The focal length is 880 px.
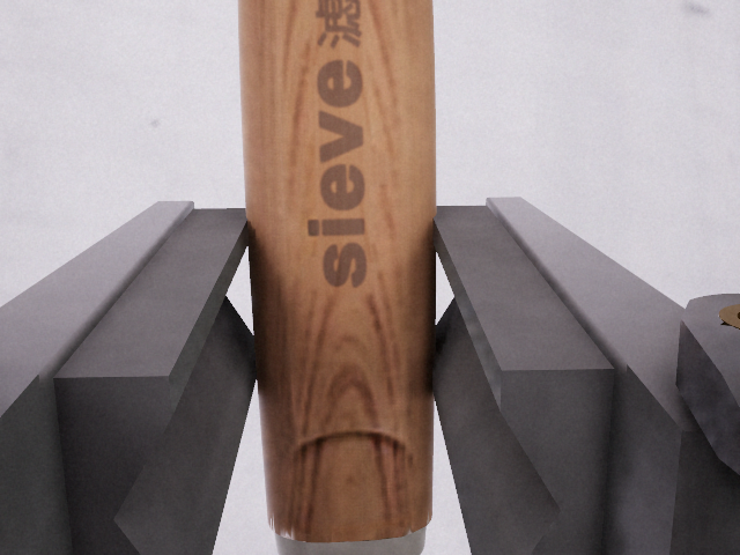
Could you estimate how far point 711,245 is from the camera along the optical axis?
0.908 feet

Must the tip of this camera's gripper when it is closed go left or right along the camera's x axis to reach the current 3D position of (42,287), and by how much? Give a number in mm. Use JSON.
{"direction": "left", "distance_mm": 24}

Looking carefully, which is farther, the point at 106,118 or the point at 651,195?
the point at 651,195

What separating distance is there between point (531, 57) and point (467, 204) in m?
0.054

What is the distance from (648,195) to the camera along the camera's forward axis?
27.2 cm

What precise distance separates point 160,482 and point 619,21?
9.95 inches

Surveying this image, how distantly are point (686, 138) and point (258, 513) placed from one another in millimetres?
177

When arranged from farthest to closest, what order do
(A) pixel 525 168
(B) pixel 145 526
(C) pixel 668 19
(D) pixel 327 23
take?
(C) pixel 668 19 → (A) pixel 525 168 → (D) pixel 327 23 → (B) pixel 145 526

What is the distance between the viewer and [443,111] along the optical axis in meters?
0.253

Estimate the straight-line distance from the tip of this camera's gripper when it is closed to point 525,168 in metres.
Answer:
0.158

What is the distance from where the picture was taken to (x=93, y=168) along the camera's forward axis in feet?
0.711

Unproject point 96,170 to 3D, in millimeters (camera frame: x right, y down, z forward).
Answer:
(-67, -26, 217)

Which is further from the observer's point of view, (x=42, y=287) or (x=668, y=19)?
(x=668, y=19)

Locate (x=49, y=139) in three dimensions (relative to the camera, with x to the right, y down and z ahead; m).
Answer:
(-0.078, -0.033, 0.214)

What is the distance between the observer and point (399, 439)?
0.103 m

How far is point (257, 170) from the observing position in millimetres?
101

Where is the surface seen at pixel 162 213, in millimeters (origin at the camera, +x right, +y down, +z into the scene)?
(-24, -8, 104)

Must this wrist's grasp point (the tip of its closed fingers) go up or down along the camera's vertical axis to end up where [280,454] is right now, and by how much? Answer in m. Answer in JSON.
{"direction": "down", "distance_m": 0.019}

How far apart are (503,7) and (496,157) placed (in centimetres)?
4.9

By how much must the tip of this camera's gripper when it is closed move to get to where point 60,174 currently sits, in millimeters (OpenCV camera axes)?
(-71, -27, 101)

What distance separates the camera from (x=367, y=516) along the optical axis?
0.341ft

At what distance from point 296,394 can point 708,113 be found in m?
0.229

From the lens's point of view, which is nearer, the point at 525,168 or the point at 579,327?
the point at 579,327

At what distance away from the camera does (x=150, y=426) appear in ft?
0.193

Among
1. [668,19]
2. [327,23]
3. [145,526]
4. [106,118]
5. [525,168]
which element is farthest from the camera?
[668,19]

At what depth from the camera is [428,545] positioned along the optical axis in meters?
0.226

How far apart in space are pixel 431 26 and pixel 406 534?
0.197ft
